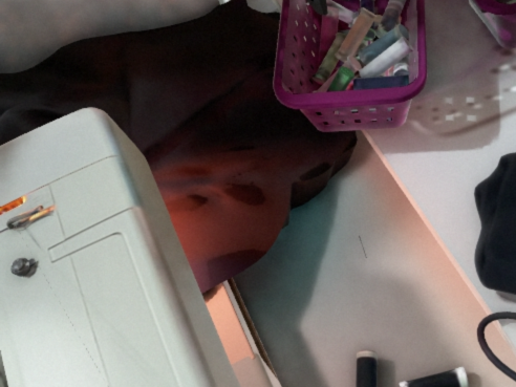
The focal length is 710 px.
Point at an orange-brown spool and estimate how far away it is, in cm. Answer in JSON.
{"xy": [366, 20], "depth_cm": 67.5}
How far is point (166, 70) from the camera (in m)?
0.731
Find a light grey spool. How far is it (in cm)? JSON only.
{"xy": [374, 70], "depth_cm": 66.3}
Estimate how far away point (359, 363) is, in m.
0.629
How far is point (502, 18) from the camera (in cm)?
65.8
